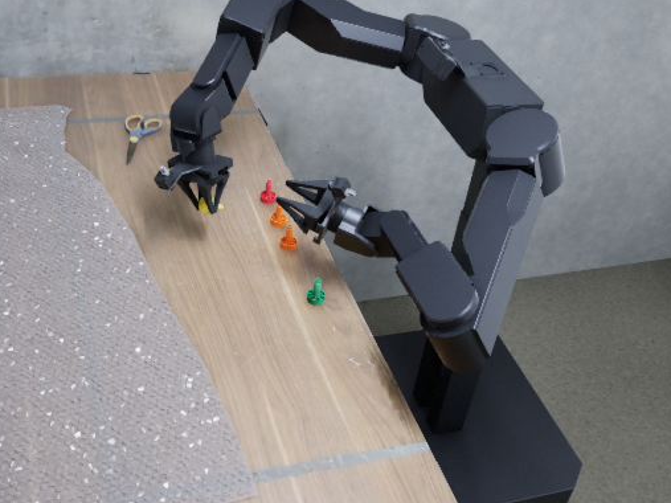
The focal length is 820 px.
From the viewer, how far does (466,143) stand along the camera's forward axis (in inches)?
57.83

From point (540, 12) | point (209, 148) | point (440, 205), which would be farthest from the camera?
point (440, 205)

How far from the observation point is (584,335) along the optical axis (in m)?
2.808

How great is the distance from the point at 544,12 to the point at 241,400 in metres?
1.612

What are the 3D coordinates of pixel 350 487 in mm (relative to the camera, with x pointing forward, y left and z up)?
(1149, -21, -337)

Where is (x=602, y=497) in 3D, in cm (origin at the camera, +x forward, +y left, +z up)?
(226.2, -75.5, -69.3)

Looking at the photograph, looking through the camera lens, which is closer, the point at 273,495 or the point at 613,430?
the point at 273,495

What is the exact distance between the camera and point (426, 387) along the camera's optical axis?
2.065 metres

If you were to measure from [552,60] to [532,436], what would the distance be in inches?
44.39

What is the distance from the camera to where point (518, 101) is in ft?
4.635

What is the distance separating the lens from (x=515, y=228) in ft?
4.033

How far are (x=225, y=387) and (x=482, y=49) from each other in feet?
2.641

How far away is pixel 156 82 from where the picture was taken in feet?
6.717

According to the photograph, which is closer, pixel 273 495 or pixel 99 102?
pixel 273 495

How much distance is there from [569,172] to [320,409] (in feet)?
5.888

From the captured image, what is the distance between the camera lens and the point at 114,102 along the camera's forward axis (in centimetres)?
194.4

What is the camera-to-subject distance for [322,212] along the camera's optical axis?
139.6cm
